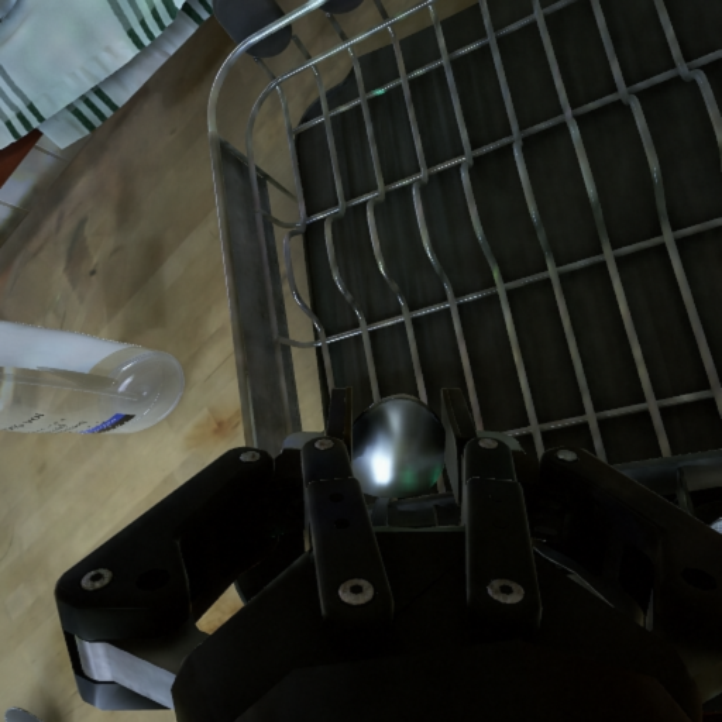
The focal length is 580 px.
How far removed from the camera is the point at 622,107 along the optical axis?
13.60 inches

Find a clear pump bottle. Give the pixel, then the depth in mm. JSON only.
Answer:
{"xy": [44, 381], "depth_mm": 387}

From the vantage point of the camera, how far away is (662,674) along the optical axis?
9.1 centimetres

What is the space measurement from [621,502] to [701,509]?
188 millimetres

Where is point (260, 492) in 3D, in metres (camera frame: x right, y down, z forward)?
(-0.025, 0.032, 0.143)

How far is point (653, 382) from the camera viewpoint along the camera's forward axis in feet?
1.02

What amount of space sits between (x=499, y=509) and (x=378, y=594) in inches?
1.36

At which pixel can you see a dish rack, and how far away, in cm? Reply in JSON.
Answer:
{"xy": [261, 299], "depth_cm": 38.0}

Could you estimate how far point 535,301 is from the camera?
0.35 meters

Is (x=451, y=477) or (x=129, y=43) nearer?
(x=451, y=477)

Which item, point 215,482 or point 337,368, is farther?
point 337,368

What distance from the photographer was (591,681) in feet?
0.21

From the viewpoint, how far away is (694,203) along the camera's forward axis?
319 mm

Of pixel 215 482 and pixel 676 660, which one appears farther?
pixel 215 482

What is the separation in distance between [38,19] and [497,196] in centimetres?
32.8

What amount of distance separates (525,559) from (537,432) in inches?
9.08

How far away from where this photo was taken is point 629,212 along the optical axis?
0.33 m

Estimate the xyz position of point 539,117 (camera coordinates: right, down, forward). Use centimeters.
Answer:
(11.3, -15.4, 36.9)

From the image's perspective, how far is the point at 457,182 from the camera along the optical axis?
15.16 inches
